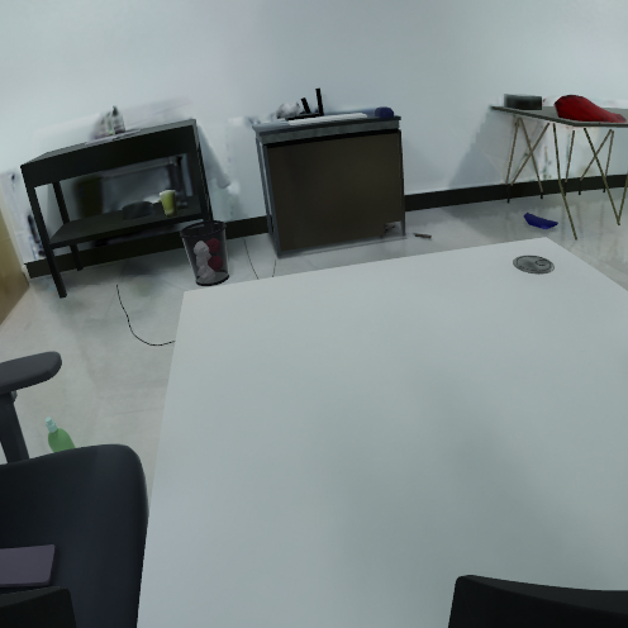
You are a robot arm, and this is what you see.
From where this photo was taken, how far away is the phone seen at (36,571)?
approx. 52.2 cm
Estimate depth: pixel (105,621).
approx. 46.9 cm
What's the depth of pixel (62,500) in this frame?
approx. 65.5 cm
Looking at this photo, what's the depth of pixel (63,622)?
approx. 6.1 cm
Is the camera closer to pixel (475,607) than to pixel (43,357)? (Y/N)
Y
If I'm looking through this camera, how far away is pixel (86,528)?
approx. 60.4 cm
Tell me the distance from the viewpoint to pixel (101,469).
approx. 71.5 cm
